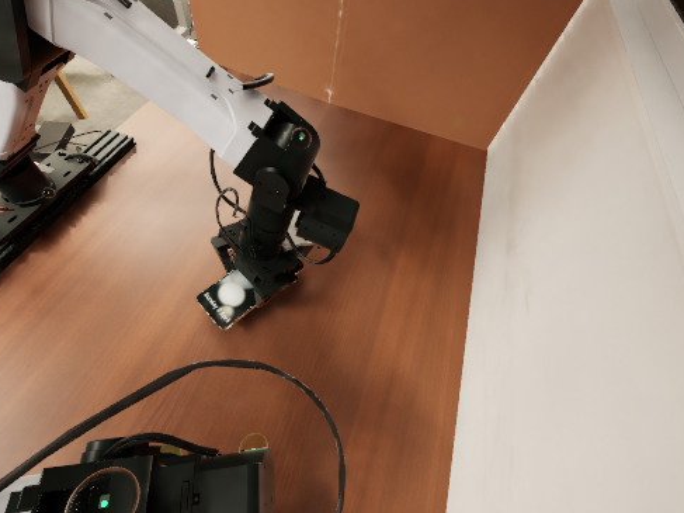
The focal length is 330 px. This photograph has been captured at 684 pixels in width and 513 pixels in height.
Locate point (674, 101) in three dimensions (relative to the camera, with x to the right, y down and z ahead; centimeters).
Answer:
(35.2, -16.4, 34.7)

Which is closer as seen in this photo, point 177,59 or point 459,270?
point 177,59

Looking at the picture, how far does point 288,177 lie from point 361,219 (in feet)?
1.185

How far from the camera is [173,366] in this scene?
0.473m

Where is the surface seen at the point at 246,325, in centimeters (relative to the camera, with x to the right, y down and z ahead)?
(-15.3, 10.9, 51.9)

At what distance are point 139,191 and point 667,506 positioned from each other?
770 mm

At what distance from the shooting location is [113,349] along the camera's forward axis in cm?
47.2

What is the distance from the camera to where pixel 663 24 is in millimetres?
416

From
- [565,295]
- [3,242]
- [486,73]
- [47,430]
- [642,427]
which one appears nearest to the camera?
[642,427]

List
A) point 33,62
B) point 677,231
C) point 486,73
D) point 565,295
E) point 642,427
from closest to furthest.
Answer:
point 642,427
point 677,231
point 33,62
point 565,295
point 486,73

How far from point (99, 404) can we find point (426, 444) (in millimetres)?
454

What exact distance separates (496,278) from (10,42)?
612 mm

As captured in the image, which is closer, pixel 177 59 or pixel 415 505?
pixel 177 59

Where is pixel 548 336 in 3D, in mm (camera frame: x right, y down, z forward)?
(222, 86, 354)

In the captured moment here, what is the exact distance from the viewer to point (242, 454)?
287mm

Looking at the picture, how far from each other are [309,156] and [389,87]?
0.556 metres

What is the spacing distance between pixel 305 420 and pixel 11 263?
0.528 m

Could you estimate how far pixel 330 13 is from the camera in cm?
68.2

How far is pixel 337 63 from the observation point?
2.493ft

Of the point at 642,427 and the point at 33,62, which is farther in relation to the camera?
the point at 33,62

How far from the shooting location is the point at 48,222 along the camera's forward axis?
55.4 cm

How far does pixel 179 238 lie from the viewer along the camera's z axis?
581 mm

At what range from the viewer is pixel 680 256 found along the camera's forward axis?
24.1cm
